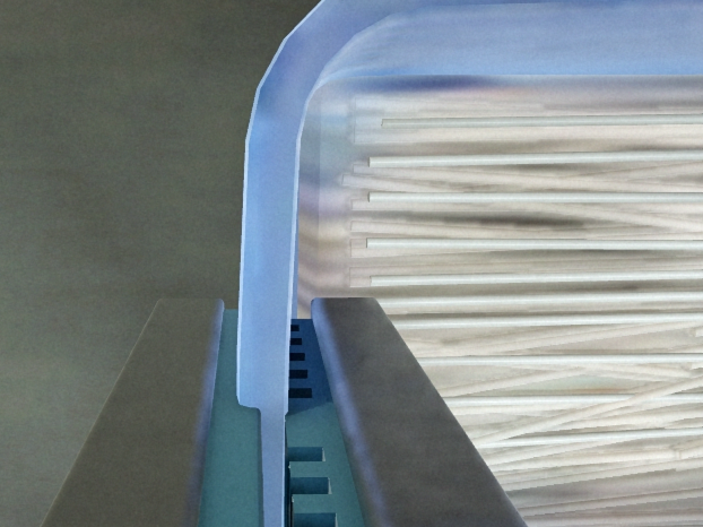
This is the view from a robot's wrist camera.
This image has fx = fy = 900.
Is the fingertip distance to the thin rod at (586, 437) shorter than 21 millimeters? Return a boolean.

false

